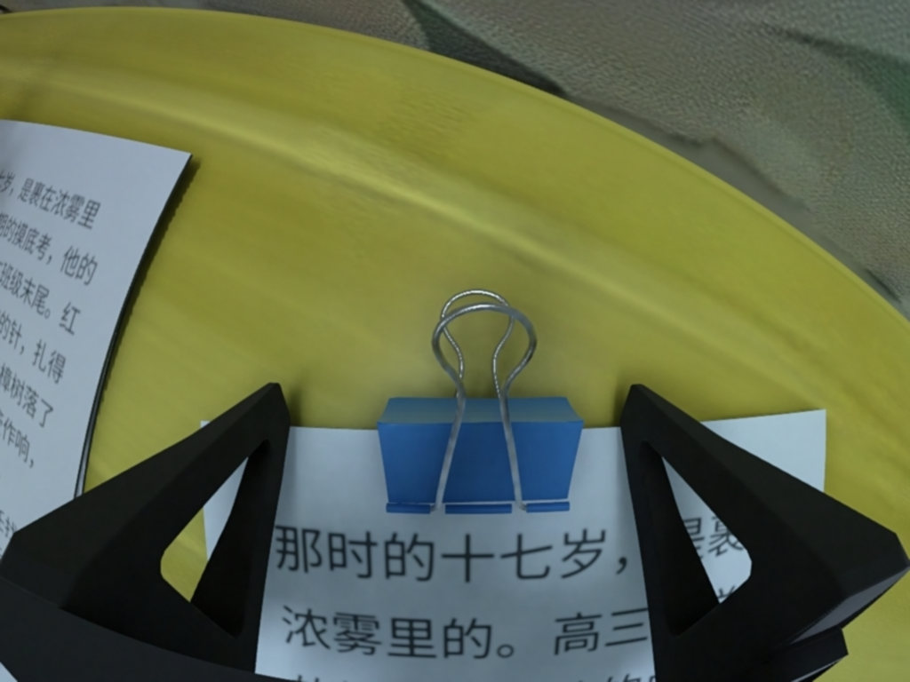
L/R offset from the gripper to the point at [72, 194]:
Left: 6in
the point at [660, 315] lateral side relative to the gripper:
Right
